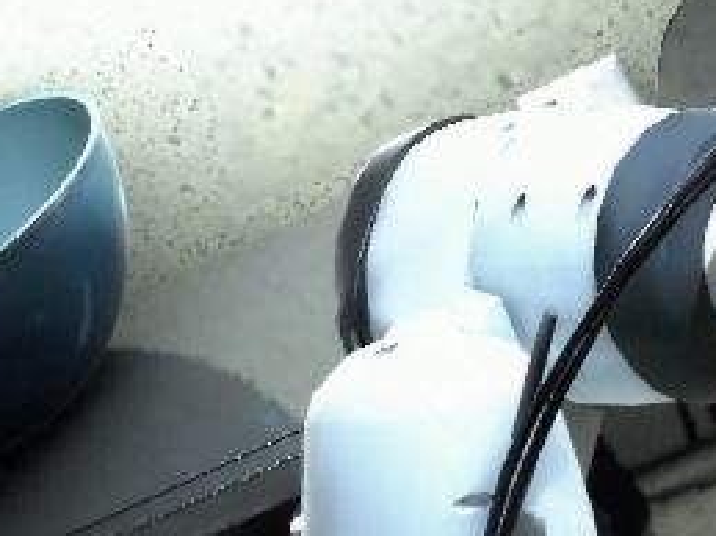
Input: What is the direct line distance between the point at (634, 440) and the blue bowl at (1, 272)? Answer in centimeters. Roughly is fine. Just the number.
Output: 37
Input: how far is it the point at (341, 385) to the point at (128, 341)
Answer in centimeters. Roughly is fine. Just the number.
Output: 107
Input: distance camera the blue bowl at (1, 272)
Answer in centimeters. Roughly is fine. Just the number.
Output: 243
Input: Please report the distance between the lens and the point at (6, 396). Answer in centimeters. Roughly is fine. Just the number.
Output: 247
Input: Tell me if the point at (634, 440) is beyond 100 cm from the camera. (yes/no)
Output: Yes.
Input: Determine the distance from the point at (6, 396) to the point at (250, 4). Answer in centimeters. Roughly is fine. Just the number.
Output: 30
